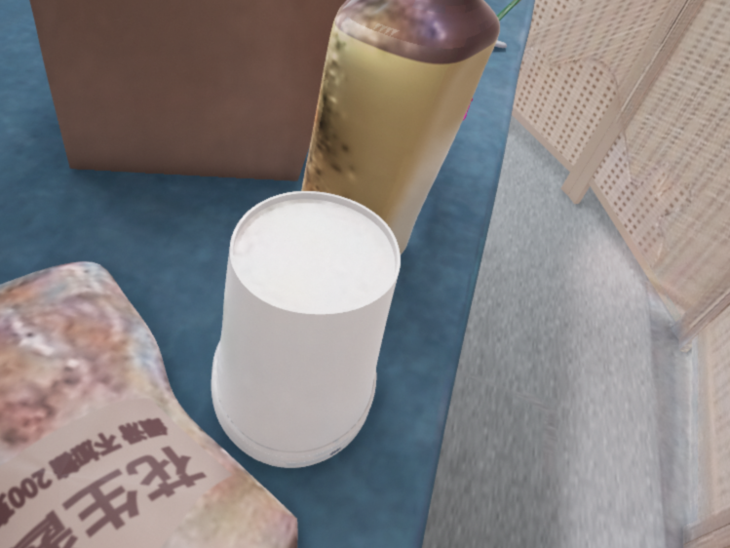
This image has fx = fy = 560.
Guess how far the surface at (298, 450) is from the lens. Measure in cm. -> 22.8 centimetres
Guess how far the surface at (269, 325) is from the lens. Measure in cm. -> 17.5 centimetres
Guess how far the surface at (535, 36) is from the lens. Measure in cm. -> 153.8 centimetres
Guess how far the surface at (645, 243) is from the lens. Measure in cm. -> 136.4 centimetres
Guess how far the surface at (155, 372) is from the lens. Measure in cm. -> 24.2 centimetres
Guess how far the surface at (713, 425) is from the lens. Measure in cm. -> 105.3 centimetres
